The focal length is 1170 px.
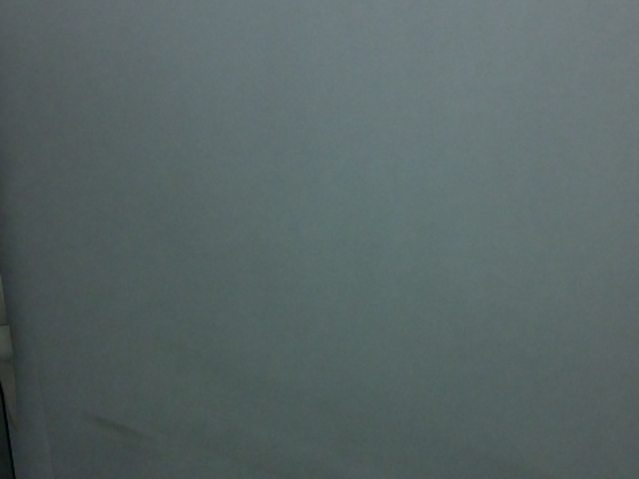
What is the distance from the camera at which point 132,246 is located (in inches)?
87.29

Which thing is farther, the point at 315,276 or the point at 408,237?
the point at 315,276

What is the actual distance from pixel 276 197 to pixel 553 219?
49.9cm

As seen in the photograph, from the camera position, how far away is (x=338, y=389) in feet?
6.765

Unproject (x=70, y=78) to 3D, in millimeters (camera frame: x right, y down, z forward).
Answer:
(-450, -290, 2141)

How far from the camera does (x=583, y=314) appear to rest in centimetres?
173.1

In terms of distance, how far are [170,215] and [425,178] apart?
0.550 m

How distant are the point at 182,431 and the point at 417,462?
21.56 inches

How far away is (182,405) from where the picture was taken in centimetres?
231.0

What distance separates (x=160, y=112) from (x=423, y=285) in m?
0.559

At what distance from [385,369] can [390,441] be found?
0.146 metres

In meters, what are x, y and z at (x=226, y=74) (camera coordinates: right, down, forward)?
(-0.152, -0.270, 1.938)

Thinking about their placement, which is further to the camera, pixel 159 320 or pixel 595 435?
pixel 159 320

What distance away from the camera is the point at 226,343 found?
217.5 cm

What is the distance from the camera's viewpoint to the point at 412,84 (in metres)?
1.749

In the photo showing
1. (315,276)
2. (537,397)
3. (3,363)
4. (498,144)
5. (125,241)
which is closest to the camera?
(498,144)

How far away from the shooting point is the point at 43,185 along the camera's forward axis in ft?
7.514

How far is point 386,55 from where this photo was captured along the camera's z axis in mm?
1755

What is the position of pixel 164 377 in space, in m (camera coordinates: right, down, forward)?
(-0.305, 0.272, 2.307)

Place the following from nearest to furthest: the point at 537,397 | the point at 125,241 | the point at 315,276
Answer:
the point at 537,397, the point at 315,276, the point at 125,241

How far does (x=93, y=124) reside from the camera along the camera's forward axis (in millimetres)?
2152

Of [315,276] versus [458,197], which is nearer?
[458,197]

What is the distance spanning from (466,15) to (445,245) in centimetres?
36.4
